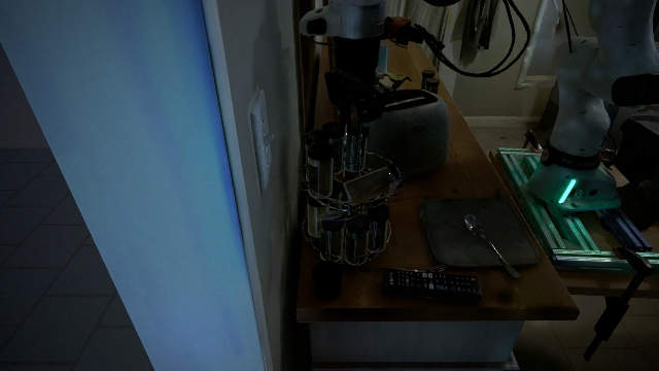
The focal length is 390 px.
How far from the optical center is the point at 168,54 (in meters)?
0.275

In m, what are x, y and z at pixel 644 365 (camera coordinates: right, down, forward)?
(1.217, 0.695, 1.517)

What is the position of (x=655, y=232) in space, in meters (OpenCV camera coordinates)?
(0.846, 0.122, 1.019)

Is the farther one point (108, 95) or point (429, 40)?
point (429, 40)

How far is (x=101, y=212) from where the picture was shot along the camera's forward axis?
36.0 cm

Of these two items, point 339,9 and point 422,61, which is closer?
point 339,9

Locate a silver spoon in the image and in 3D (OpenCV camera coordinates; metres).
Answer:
(470, 224), at (0.299, 0.082, 0.834)

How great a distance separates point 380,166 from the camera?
93.1 cm

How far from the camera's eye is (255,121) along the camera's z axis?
1.430 ft

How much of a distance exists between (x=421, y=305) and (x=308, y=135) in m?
0.357

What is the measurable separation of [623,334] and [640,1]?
145.2 cm

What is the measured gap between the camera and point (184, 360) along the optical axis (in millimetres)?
498

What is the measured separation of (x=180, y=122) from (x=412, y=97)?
813 mm

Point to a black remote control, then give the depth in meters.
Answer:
(448, 291), 0.678 meters

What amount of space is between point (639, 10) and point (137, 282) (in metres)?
0.973

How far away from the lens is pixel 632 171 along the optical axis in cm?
93.8

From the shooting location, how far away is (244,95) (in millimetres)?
403

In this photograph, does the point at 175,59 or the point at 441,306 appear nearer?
the point at 175,59

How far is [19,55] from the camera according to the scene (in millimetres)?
278
